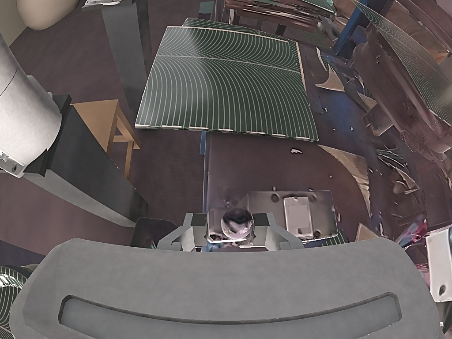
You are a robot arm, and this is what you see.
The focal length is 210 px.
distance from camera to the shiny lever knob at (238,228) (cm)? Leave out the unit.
12.1
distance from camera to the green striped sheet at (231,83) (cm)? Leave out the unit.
42.3
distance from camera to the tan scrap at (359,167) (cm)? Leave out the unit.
40.6
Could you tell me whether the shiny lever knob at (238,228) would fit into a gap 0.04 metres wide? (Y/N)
Y
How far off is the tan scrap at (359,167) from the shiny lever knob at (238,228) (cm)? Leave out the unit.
41.2
